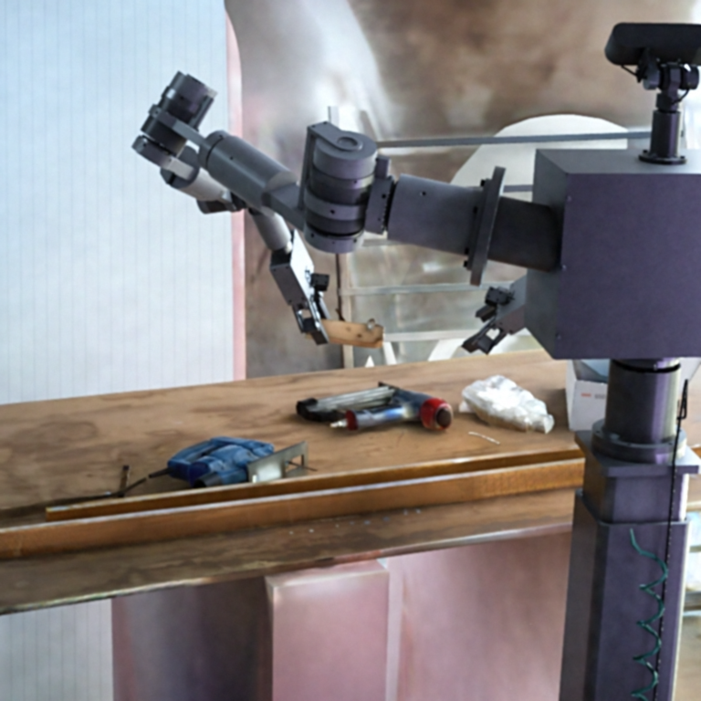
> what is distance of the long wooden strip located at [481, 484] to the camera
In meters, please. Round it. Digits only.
3.0
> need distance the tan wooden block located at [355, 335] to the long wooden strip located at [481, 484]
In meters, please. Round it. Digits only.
0.4
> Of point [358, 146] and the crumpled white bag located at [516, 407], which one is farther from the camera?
crumpled white bag located at [516, 407]
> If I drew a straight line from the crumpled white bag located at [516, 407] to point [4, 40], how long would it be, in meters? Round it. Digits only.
1.4
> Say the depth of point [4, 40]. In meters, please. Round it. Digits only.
3.9
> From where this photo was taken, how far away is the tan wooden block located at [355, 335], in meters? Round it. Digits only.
3.2
